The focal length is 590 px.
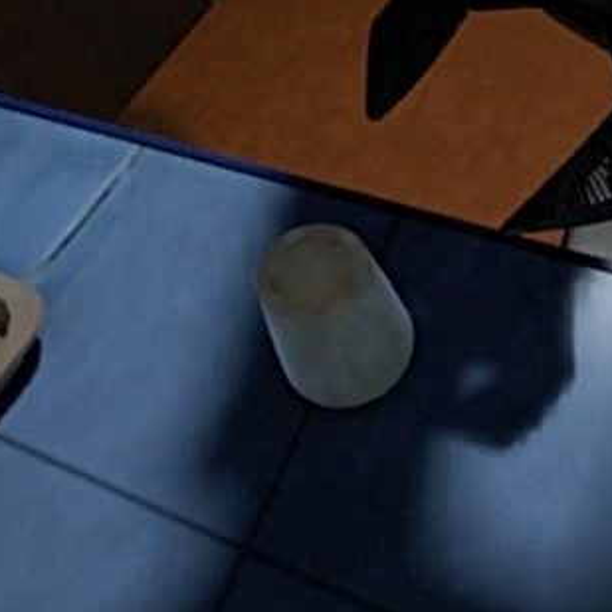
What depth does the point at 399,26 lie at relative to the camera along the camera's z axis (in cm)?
27.9

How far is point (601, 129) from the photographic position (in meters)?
0.212

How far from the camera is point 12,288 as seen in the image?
381 mm

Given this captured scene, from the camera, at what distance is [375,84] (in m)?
0.286

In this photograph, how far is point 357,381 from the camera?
0.984 ft

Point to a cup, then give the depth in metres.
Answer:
(323, 278), 0.268 metres

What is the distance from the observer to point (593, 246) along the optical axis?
925 millimetres

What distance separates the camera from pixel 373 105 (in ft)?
0.941

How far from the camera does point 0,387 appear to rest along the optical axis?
0.379m
